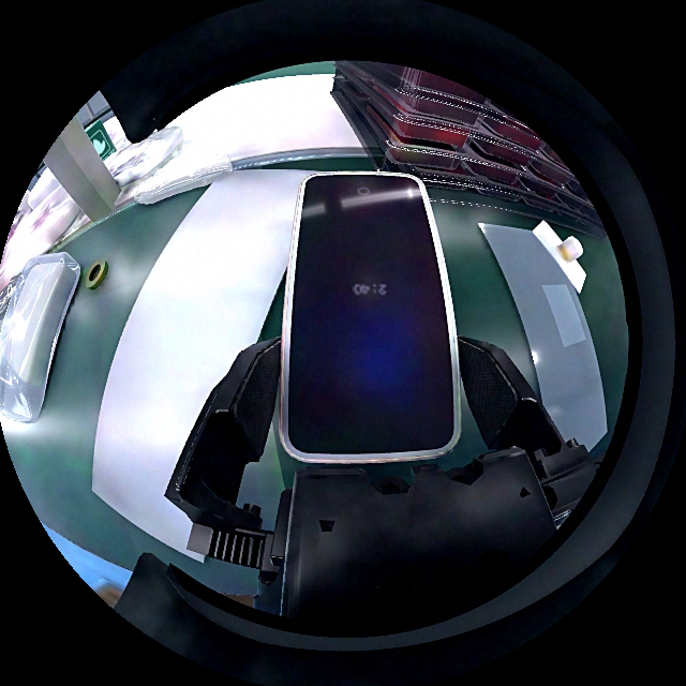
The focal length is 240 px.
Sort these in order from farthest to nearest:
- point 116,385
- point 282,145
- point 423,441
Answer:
point 282,145 > point 116,385 > point 423,441

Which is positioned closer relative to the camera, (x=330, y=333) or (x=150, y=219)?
(x=330, y=333)

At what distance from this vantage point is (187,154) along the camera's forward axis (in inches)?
7.67

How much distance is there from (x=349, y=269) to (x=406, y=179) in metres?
0.08

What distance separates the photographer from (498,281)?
0.551 ft

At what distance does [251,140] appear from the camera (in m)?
0.20

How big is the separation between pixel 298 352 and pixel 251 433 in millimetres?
41

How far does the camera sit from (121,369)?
12.3cm

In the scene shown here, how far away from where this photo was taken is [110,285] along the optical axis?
14.4 cm

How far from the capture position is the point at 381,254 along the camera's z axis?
4.25 inches

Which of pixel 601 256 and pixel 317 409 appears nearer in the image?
pixel 317 409

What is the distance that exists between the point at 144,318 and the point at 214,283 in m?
0.06

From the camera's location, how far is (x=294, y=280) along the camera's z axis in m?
0.11

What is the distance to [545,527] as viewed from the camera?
0.053 ft

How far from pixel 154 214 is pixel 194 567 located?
307 millimetres

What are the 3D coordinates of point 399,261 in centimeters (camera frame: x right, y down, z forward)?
(2.6, -3.8, 10.7)

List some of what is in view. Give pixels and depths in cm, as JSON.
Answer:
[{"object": "smartphone", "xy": [358, 352], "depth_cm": 9.8}, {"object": "translucent film sheet", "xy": [557, 336], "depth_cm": 15.4}, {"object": "white knobbed plate", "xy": [567, 253], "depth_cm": 17.6}, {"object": "grey metal post", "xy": [105, 205], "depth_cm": 15.6}]

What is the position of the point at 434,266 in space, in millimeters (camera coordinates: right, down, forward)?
(44, -36, 106)
